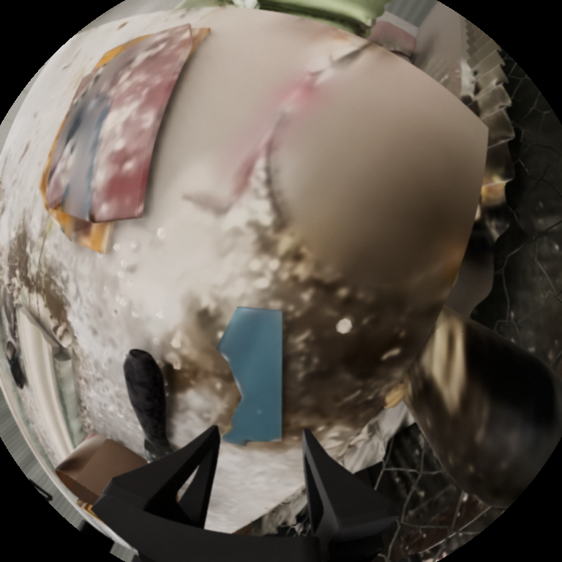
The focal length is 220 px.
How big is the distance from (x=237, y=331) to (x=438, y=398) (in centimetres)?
12.8

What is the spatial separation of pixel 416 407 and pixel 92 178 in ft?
0.890

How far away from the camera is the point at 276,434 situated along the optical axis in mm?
139

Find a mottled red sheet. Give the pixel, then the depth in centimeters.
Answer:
(95, 182), 10.2 centimeters

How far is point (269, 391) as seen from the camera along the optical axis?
132 millimetres

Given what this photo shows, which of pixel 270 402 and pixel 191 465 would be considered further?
pixel 270 402

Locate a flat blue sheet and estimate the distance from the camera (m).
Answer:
(258, 345), 0.127 m

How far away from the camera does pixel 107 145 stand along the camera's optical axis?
3.83 inches

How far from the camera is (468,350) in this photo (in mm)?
95

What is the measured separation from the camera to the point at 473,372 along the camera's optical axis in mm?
82

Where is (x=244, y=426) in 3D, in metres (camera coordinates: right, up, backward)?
(-0.027, -0.108, -0.138)

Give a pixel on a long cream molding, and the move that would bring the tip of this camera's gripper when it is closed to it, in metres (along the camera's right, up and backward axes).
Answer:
(41, 347), offset (-0.231, 0.023, -0.013)

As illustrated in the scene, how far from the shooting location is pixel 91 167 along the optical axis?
0.099 metres

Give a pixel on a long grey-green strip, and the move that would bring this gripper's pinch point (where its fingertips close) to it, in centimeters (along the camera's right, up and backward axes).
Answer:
(66, 389), offset (-20.8, -2.0, -2.1)

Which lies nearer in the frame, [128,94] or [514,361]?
[514,361]

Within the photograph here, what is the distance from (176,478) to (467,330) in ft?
0.593

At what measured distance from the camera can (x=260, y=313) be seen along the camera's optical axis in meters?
0.123

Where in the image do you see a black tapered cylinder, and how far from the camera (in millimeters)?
[150, 405], 115 millimeters

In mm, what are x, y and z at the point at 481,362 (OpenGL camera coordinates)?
(111, -45, -81)

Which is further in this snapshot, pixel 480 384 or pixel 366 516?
pixel 480 384

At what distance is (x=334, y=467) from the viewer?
0.212 feet

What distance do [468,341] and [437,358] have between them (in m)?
0.024
